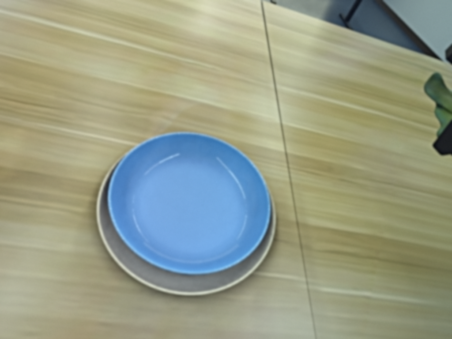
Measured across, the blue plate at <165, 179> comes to 19.3 centimetres.
